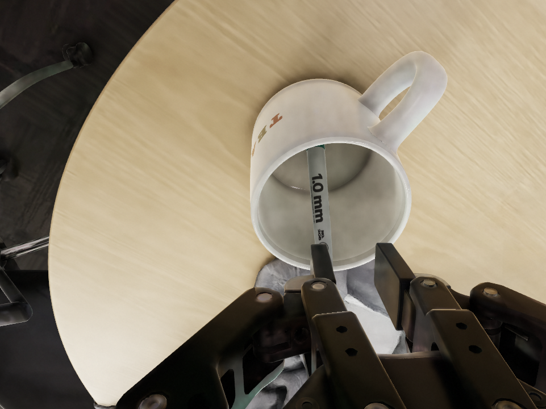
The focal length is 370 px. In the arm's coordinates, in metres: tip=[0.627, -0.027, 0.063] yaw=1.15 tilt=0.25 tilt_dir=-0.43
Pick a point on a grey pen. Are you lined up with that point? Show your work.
Grey pen: at (325, 236)
Going straight down, the gripper lands at: (322, 150)
Offset right in the image ≈ -0.007 m
Offset up in the image ≈ -0.016 m
Image right, in the arm's axes = (cos(yaw), sin(yaw)) = (cos(1.15), sin(1.15)) = (0.408, 0.913)
Image up, in the arm's axes = (-sin(yaw), cos(yaw)) = (-0.913, 0.408)
Move = offset right × image right + offset up × image up = -0.007 × (0.408, 0.913) + (-0.016) × (-0.913, 0.408) = (0.012, -0.013) m
Goal = tip + move = (0.627, -0.027) + (0.012, -0.013) = (0.639, -0.040) m
Length of the move = √(0.012² + (-0.013)²) = 0.018 m
Lined up (within 0.02 m)? 0.018 < 0.02, so yes
